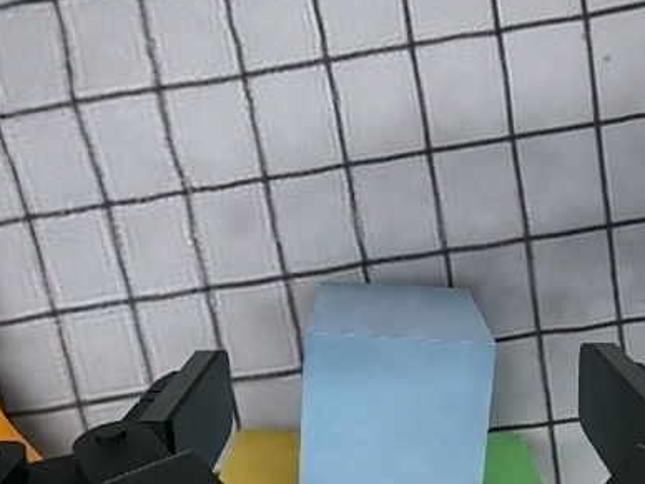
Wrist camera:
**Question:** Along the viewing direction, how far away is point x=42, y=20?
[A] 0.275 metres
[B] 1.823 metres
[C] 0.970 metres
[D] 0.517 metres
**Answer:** A

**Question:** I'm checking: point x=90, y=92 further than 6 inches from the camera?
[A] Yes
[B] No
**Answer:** A

